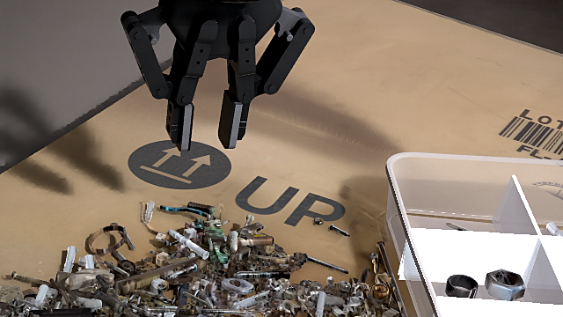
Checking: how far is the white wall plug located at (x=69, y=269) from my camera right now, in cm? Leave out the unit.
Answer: 111.2
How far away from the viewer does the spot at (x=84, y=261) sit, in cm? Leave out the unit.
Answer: 111.2
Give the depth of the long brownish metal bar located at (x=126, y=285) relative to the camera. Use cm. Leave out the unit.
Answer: 108.7
